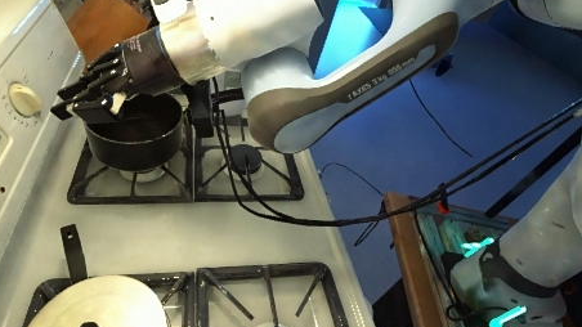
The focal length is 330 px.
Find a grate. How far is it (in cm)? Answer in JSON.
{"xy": [184, 287], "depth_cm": 51.1}
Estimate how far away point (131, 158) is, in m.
0.60
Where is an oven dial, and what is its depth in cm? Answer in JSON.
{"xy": [21, 102], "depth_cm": 47.7}
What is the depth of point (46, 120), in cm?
53.6
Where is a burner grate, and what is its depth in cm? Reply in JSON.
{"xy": [200, 153], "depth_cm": 72.9}
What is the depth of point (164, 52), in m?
0.38
